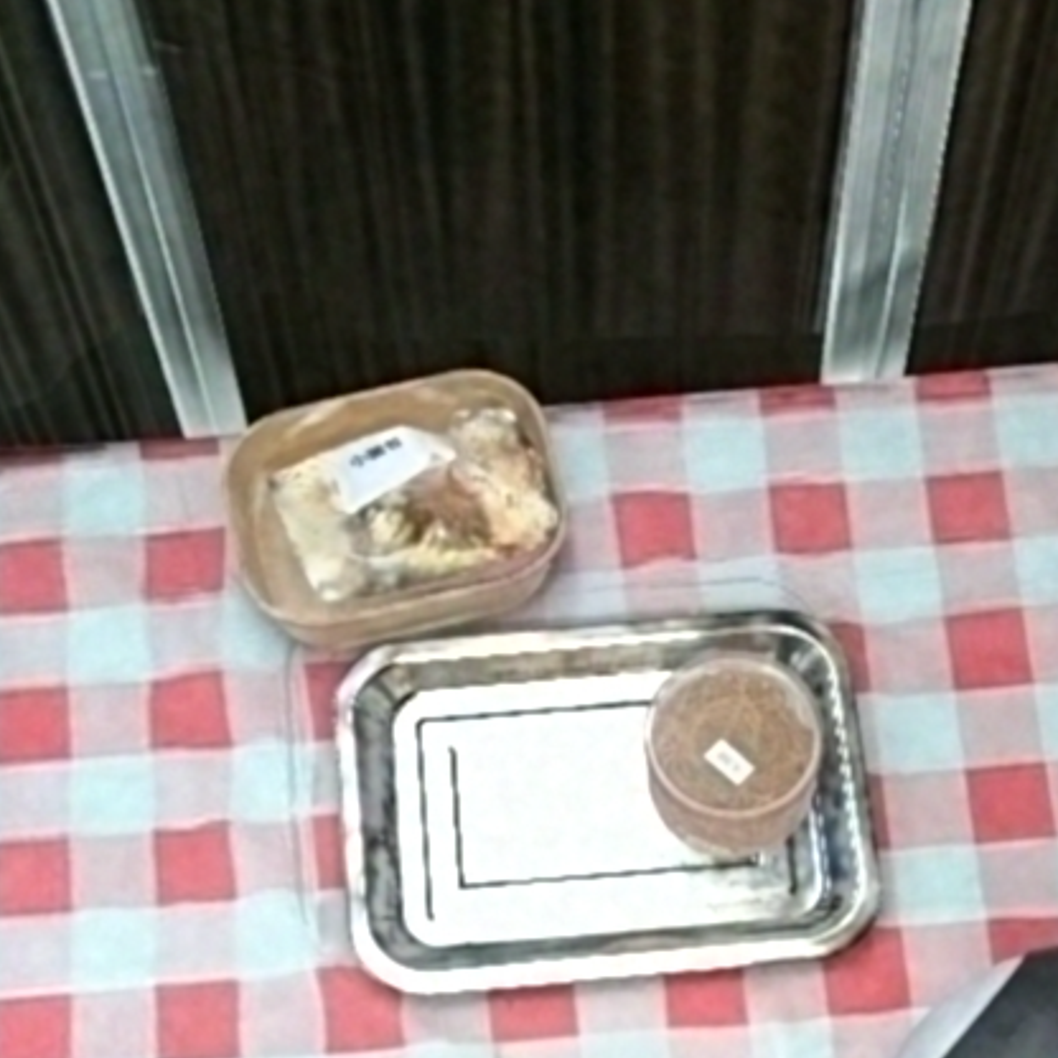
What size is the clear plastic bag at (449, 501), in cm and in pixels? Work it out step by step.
True size ≈ 13.7 cm
Edge pixels: (290, 541), (548, 477)
Size in the image = sqrt((548 - 290)^2 + (541 - 477)^2) = 266 px
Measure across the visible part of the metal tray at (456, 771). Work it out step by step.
True size ≈ 25.7 cm
Edge pixels: (341, 824), (866, 777)
Size in the image = sqrt((866 - 341)^2 + (824 - 777)^2) = 527 px
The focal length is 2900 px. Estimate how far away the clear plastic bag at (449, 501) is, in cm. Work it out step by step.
Distance from the camera = focal length * true size / size in the image = 2900 * 13.7 / 266 = 149.4 cm
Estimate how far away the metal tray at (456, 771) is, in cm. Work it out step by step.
Distance from the camera = focal length * true size / size in the image = 2900 * 25.7 / 527 = 141.4 cm
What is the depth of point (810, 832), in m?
1.421
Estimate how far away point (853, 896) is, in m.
1.395
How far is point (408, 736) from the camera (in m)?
1.447
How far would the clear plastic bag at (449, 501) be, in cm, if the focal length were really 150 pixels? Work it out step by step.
Distance from the camera = focal length * true size / size in the image = 150 * 13.7 / 266 = 7.7 cm
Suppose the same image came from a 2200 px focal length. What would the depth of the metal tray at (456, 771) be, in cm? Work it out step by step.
Distance from the camera = focal length * true size / size in the image = 2200 * 25.7 / 527 = 107.3 cm
